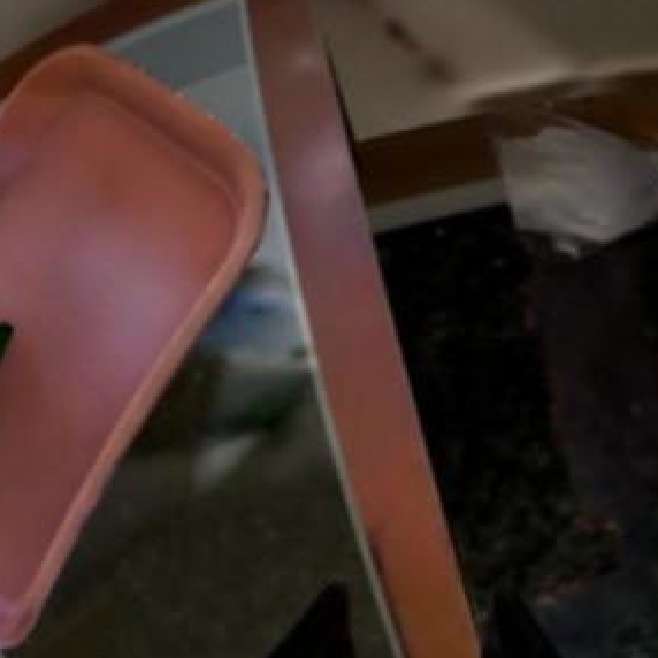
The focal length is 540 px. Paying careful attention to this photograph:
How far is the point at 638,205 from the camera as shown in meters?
0.601

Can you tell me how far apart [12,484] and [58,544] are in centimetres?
8.1

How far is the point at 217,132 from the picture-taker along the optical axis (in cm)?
27.5

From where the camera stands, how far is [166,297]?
1.020ft

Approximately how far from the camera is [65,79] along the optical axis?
1.044 ft

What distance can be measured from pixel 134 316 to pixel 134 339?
14 mm

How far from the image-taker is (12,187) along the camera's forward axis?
0.340m

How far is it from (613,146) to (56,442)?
0.701 meters

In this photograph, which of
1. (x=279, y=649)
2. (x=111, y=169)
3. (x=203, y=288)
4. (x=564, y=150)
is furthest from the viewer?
(x=564, y=150)

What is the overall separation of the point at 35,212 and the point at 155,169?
0.099 metres

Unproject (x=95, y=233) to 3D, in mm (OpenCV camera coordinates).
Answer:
(-152, -62, 324)

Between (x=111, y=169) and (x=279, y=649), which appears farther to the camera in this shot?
(x=111, y=169)

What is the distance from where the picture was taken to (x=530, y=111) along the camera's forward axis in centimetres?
64.7

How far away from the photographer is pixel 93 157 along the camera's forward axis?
0.331m

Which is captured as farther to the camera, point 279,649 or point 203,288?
point 203,288

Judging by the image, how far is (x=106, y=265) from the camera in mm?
321

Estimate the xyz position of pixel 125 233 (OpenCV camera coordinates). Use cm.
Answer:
(-12.9, -6.0, 32.0)

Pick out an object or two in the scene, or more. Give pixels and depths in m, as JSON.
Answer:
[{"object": "grey plastic bag", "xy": [555, 196], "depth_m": 0.618}, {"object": "pink tray", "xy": [120, 247], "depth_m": 0.320}]
